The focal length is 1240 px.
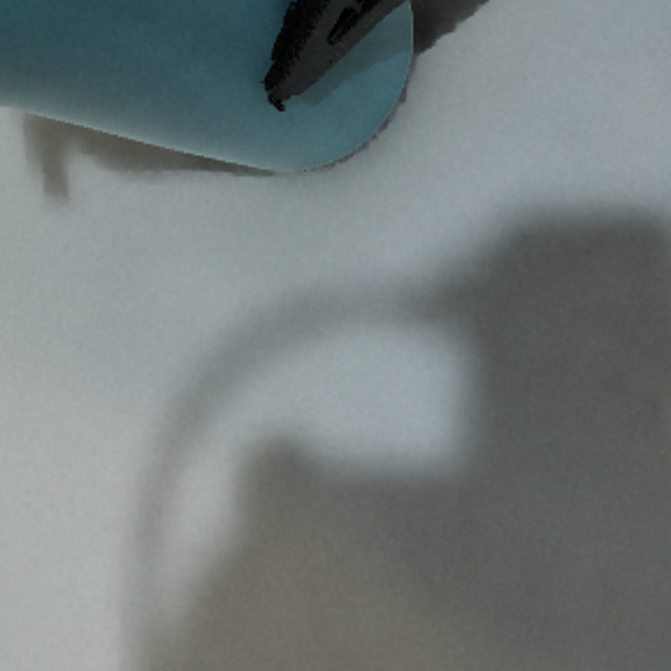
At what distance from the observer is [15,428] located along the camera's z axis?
393 mm

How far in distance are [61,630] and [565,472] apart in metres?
0.17

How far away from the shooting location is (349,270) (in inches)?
14.35

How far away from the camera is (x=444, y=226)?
35.7 cm

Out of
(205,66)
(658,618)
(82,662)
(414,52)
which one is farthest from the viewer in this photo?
(82,662)

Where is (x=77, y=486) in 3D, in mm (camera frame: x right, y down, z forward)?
(-81, 47, 387)

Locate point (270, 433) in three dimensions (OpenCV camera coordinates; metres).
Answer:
(-0.019, 0.029, 0.370)

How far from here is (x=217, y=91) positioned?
263mm

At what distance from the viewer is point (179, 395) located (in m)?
0.38

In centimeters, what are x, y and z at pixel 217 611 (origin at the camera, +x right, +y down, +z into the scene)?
(-3.6, 8.4, 37.4)

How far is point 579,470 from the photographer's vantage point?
0.34 m

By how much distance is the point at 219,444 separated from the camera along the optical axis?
0.37 meters

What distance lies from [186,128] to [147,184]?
108 mm

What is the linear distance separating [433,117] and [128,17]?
6.19 inches

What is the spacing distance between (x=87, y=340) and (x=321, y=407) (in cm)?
7.9

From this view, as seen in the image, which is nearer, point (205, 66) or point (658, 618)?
point (205, 66)

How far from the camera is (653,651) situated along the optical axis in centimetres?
33.9

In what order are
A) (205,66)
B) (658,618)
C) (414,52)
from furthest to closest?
(414,52)
(658,618)
(205,66)

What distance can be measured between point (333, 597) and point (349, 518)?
0.079 feet

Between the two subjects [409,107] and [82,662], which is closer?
[409,107]

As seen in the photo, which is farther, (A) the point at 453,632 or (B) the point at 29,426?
(B) the point at 29,426

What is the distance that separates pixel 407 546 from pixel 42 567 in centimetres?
11.8

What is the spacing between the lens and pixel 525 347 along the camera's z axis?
0.35 metres
